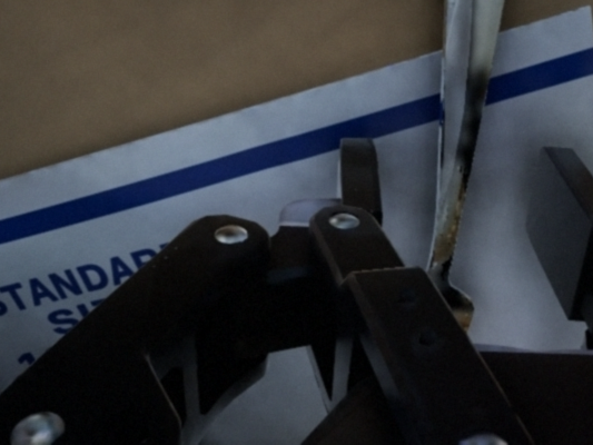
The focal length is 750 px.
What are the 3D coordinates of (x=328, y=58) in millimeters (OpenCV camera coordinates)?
(7, -37, 170)

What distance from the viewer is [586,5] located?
0.162 metres

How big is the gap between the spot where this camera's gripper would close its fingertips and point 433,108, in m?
0.017

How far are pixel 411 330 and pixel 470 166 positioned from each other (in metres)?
0.081

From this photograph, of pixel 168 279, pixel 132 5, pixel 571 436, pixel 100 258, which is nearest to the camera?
pixel 571 436

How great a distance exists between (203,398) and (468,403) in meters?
0.052

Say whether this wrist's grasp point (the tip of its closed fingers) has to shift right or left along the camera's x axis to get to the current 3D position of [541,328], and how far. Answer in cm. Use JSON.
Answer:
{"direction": "right", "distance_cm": 3.2}

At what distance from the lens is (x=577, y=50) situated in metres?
0.165

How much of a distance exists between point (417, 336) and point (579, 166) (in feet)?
0.266

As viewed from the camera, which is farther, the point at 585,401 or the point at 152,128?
the point at 152,128

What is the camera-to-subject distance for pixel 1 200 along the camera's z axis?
0.186m

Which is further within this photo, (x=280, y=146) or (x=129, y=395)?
(x=280, y=146)

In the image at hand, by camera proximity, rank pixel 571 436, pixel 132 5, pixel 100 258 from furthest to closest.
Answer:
pixel 100 258
pixel 132 5
pixel 571 436

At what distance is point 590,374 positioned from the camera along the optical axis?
96mm

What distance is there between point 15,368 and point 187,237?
0.119m

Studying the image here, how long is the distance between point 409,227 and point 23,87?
0.098 metres

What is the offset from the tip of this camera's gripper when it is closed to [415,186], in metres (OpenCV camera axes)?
(-0.006, 0.001, 0.010)

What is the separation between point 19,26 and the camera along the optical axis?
0.552 ft

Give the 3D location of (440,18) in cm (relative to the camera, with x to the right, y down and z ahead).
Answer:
(3.2, -4.5, 16.4)

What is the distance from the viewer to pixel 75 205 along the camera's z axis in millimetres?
186

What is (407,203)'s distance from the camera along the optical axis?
0.603 ft

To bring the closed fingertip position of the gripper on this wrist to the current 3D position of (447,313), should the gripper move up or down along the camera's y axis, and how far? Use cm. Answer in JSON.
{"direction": "down", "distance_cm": 2.2}

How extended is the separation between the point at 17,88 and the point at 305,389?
0.364 feet

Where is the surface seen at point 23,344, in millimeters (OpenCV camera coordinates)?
(-75, 34, 209)

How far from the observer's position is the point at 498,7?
151mm

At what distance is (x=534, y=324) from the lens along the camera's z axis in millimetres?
202

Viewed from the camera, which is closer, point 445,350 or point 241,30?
point 445,350
